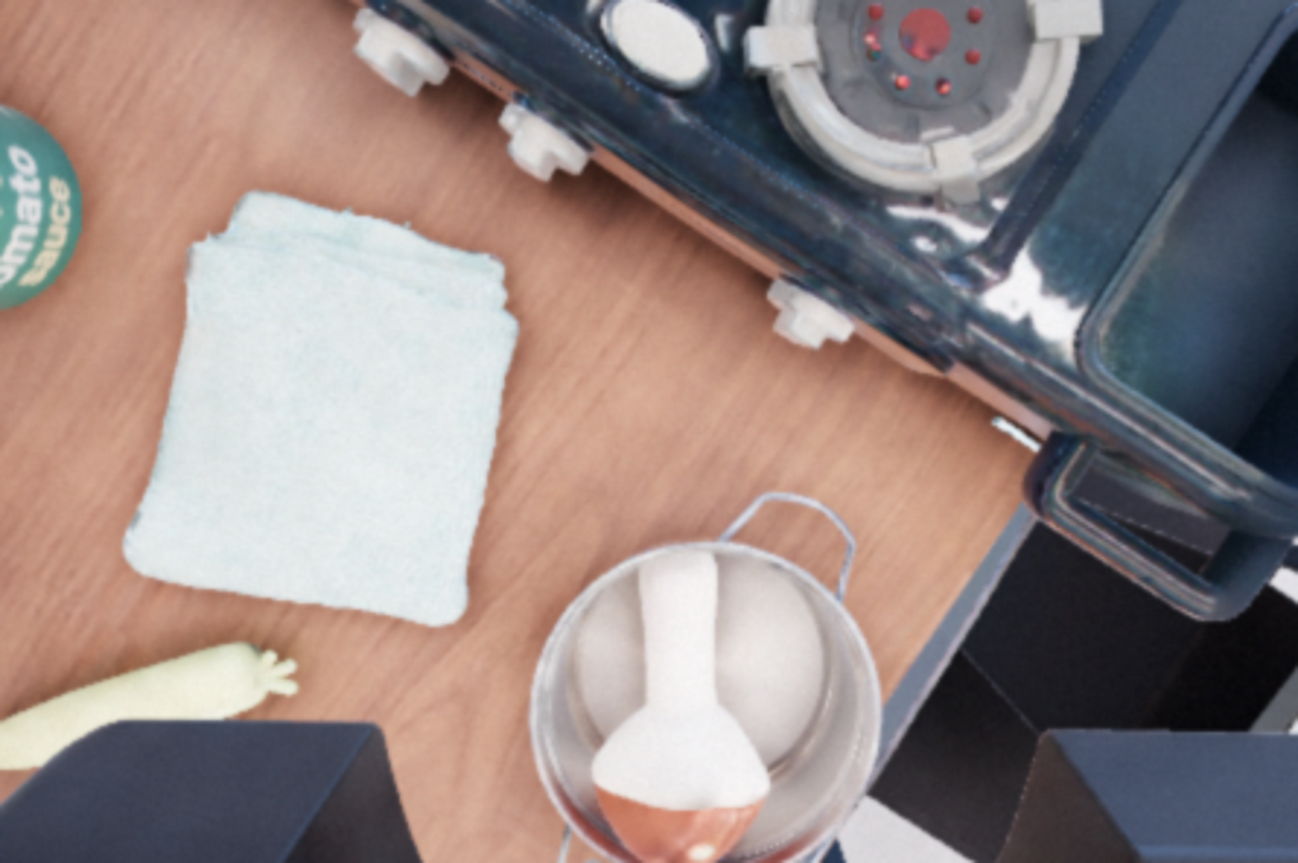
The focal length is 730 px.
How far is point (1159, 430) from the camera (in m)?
0.190
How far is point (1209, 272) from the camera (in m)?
0.220
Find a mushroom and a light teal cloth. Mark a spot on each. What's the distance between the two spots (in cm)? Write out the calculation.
Mushroom: at (684, 762), depth ≈ 19.2 cm
Light teal cloth: at (290, 304), depth ≈ 21.9 cm
Gap in the image plane ≈ 17.1 cm
Depth gap = 21.9 - 19.2 = 2.7 cm
Total distance = sqrt(gap in the image plane^2 + depth gap^2) = sqrt(17.1^2 + 2.7^2) = 17.3 cm
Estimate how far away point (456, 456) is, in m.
0.221
